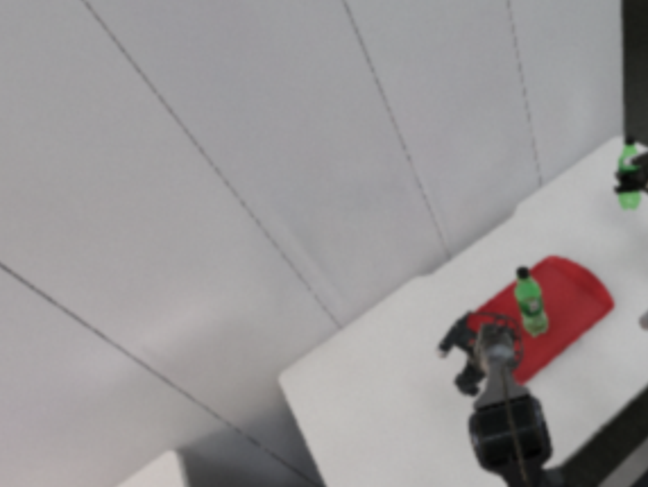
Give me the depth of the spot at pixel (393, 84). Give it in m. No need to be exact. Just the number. 1.15
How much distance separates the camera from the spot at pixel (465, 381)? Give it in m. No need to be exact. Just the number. 0.94
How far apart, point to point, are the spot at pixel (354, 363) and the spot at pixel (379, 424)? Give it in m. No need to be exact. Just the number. 0.21
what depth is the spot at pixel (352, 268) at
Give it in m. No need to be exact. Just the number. 1.39
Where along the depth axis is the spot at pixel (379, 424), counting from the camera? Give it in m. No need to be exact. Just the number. 1.23
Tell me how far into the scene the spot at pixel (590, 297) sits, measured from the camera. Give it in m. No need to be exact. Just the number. 1.15
